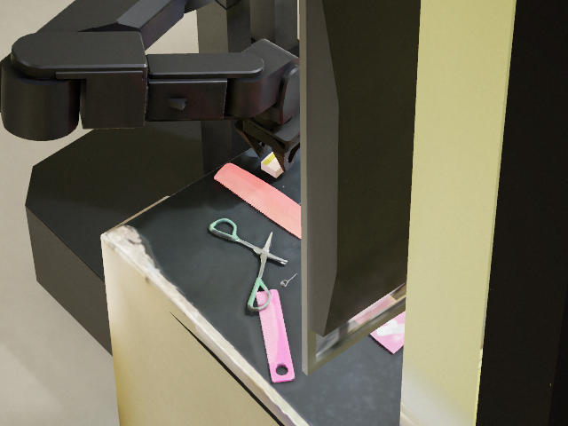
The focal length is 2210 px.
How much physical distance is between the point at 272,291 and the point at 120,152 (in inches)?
39.36

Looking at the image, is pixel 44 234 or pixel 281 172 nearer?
pixel 281 172

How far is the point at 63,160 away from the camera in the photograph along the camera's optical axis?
3810 millimetres

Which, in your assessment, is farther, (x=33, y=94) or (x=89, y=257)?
(x=89, y=257)

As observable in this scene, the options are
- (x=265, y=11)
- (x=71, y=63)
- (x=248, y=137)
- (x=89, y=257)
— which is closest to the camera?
(x=71, y=63)

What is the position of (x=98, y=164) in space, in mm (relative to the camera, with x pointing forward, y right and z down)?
(3802, -319, -83)

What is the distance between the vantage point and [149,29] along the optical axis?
2.91 m

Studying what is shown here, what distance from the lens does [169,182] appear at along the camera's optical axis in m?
3.77

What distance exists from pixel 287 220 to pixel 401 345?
0.834 feet

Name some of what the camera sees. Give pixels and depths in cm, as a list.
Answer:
- pink comb [279, 336]: 283.2 cm
- green-handled scissors [234, 238]: 293.4 cm
- large coral comb [254, 190]: 299.2 cm

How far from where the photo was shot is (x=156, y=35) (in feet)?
9.63

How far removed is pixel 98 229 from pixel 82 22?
910mm

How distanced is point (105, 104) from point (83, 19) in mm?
146

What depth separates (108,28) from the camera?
2.85m

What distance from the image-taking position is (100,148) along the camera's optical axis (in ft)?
12.55

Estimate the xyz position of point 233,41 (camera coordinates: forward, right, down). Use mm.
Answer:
(3372, -76, -262)

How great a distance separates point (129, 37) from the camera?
278.8 cm

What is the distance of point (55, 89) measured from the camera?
2730 mm
